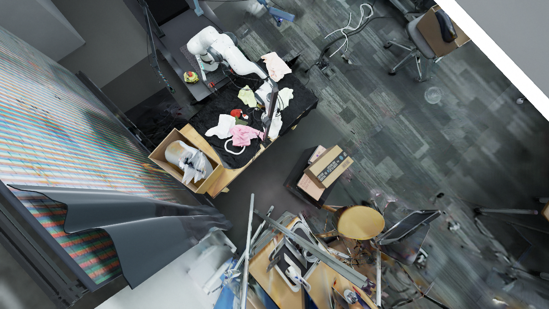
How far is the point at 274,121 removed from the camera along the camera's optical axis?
2.04m

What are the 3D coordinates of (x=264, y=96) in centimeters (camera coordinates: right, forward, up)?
(-6.4, 167.2, 38.4)

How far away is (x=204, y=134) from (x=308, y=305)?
1.43m

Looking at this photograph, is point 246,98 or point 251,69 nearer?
point 251,69

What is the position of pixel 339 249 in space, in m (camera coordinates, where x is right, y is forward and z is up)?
(0.725, 2.844, -1.068)

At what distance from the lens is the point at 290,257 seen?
1813 mm

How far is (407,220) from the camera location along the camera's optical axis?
2.18m

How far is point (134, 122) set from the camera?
2898 millimetres

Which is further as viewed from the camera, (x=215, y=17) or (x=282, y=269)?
(x=215, y=17)

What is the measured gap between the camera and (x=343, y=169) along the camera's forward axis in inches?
85.63

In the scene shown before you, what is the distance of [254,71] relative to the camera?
1.66m

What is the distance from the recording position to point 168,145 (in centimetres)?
181.8

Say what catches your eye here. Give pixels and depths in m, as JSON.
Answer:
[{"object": "metal rail", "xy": [355, 275], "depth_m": 0.829}, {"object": "long white tube", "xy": [248, 242], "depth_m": 2.027}, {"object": "grey chair", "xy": [415, 34], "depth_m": 2.744}, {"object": "stool", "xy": [357, 223], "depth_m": 2.145}]

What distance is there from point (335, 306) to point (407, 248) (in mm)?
1054

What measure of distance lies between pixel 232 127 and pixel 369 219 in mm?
1381

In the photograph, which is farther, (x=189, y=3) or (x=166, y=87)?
(x=166, y=87)

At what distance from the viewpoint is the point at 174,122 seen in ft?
9.56

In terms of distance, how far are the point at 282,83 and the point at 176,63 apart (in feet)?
3.12
